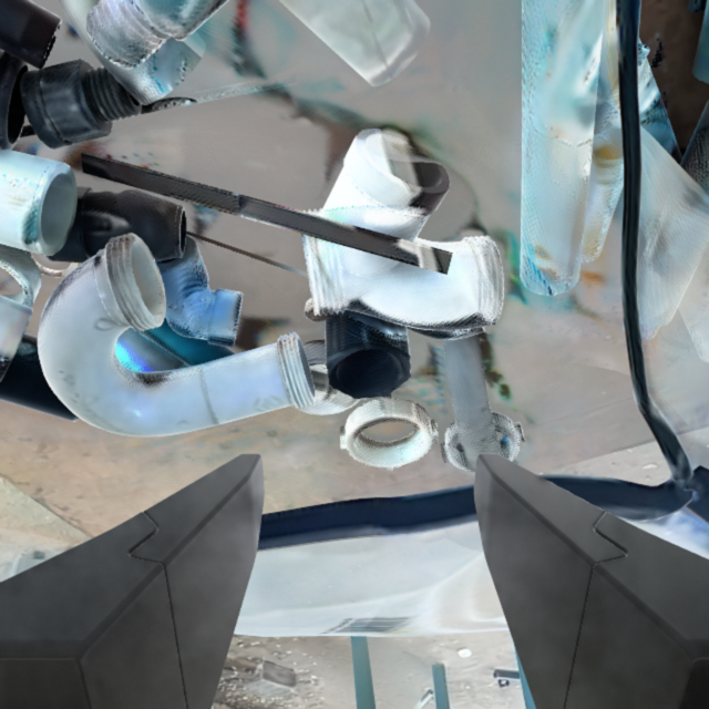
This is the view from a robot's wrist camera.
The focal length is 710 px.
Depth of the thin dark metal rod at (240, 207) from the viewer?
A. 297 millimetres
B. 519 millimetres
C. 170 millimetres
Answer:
A.
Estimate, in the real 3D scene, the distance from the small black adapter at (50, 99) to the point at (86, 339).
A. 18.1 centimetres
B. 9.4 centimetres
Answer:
B.
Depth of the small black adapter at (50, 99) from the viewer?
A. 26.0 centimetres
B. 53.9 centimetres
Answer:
A.
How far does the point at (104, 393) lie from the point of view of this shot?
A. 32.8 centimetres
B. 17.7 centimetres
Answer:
A.
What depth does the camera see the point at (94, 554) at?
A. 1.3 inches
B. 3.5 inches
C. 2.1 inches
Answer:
B.
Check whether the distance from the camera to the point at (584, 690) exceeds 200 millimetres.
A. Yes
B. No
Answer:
B.
